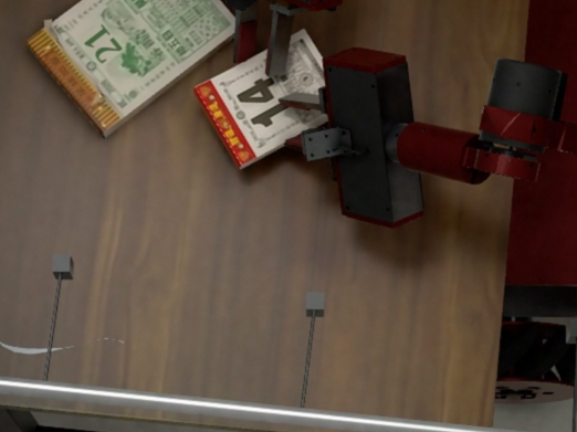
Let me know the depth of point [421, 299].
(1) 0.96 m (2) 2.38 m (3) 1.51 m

2

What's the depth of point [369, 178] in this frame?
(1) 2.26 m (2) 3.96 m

1

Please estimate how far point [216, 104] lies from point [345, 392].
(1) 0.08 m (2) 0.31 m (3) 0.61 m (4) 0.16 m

2

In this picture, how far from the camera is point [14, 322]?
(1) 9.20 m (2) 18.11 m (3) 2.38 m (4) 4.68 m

3

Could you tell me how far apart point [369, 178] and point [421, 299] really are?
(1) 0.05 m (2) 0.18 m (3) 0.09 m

2

